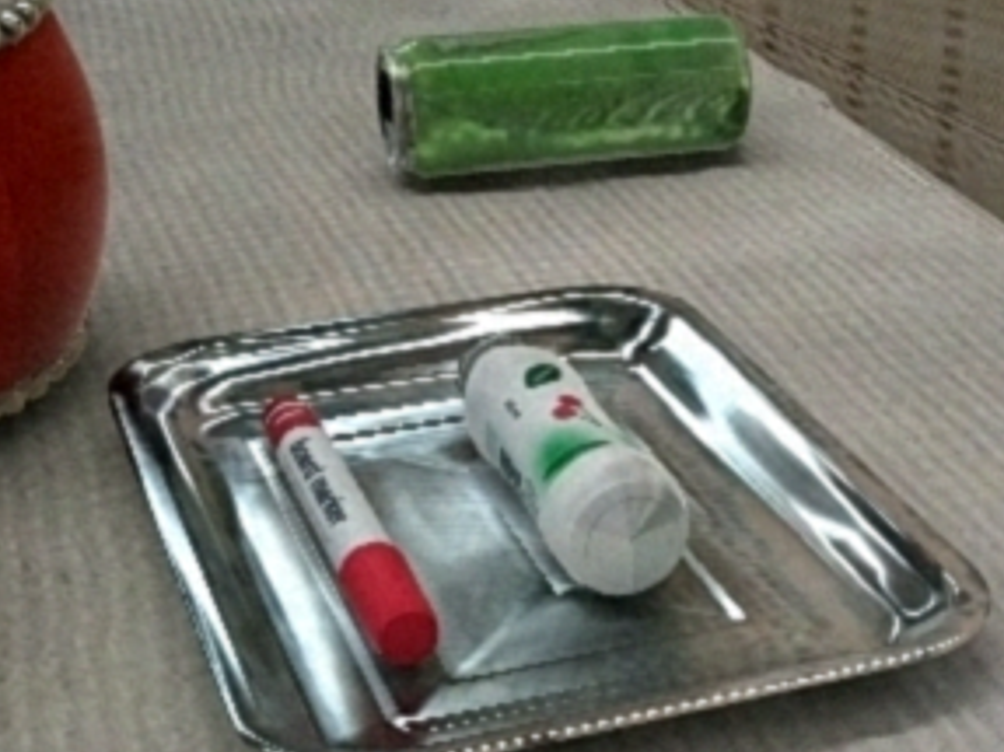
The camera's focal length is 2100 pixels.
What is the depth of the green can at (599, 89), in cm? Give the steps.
Real size ≈ 15.2 cm
Edges: (378, 110), (751, 76)
Apparent size = √((751 − 378)² + (110 − 76)²) = 375 px
Depth = focal length × real size ÷ apparent size = 2100 × 15.2 ÷ 375 = 85.1 cm
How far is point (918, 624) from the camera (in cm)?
52.5
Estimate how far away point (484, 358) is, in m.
0.61
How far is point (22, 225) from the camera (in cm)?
60.2
